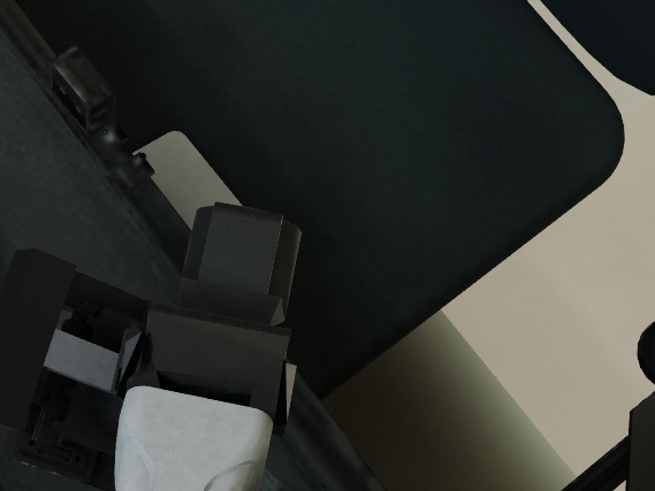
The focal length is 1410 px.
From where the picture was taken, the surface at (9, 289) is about 731 mm away.
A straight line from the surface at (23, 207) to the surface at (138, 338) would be 374 mm long.
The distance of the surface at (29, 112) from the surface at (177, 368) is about 436 mm.
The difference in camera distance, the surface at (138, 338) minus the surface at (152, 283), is -338 mm.
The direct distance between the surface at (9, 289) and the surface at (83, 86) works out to 262 mm.
